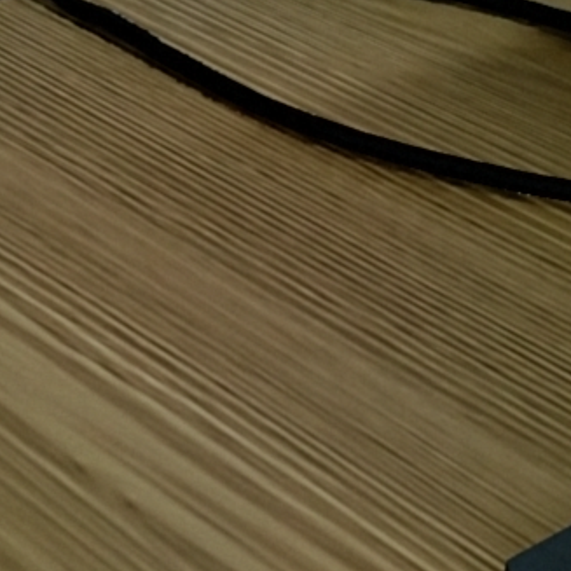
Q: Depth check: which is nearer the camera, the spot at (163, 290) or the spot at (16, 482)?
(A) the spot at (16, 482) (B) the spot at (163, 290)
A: (A)
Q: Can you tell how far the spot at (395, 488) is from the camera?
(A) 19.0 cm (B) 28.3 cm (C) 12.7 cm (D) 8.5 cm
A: (B)
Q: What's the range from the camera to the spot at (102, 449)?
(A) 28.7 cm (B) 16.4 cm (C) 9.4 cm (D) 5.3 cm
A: (A)
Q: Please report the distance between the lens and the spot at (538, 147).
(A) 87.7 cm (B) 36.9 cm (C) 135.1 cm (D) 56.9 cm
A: (B)
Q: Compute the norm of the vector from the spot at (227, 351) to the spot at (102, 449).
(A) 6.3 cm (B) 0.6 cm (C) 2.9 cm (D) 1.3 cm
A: (C)
